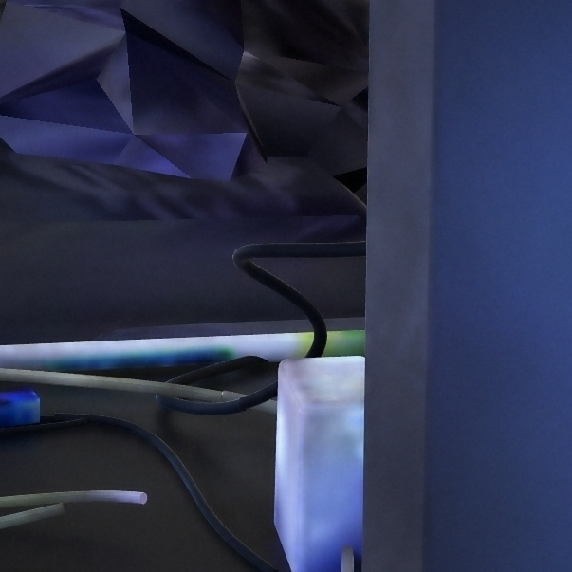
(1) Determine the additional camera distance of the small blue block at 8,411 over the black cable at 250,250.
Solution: Something like 112 millimetres.
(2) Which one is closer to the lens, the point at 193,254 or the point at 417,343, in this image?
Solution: It looks like the point at 417,343 is nearer.
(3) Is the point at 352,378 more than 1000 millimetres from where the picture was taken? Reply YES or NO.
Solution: NO.
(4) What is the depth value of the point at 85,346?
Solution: About 837 millimetres from the camera.
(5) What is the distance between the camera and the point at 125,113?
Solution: Depth: 2033 millimetres.
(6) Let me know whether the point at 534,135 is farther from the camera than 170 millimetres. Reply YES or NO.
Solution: YES.
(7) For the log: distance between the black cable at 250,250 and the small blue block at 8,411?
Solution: Roughly 147 millimetres.
